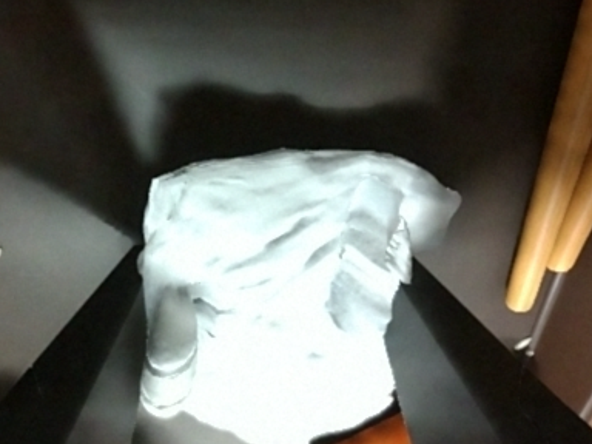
Q1. Could you estimate how far the white crumpled napkin located at [275, 236] is from the camera in centimeters? Digits only.
A1. 8.7

Q2. How far is the spot at [290, 350] away from the white crumpled napkin located at [275, 236] in centimeters? Digits only.
A2. 3.6

Q3. What is the depth separation between the spot at [551, 395] and the spot at [290, 350], the farther of the two in centimeters? Digits only.
A3. 3.9

